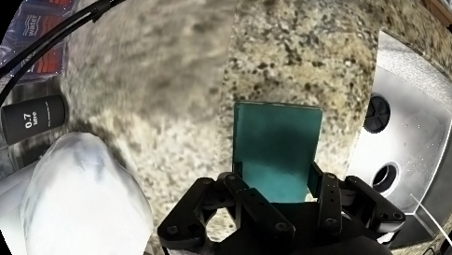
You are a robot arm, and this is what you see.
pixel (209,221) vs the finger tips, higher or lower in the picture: lower
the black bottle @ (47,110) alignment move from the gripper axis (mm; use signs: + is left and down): [+408, -69]
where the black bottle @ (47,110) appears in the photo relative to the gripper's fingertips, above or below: above
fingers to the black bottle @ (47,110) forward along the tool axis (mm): 32
